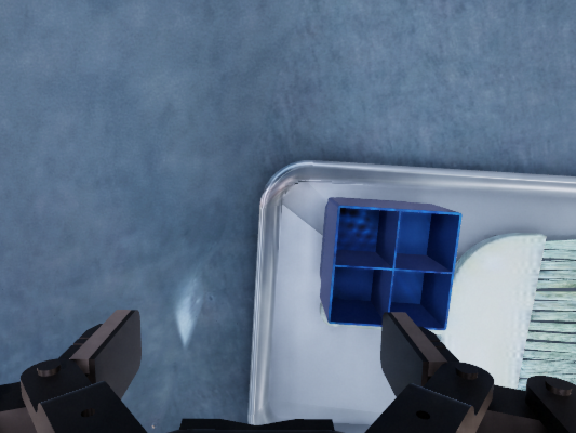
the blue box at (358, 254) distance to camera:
238 mm
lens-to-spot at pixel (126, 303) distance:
274 mm
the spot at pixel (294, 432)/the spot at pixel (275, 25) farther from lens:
The spot at pixel (275, 25)
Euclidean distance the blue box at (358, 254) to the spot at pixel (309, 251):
44 mm
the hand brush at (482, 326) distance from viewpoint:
275 mm
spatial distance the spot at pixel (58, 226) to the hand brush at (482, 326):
289 mm
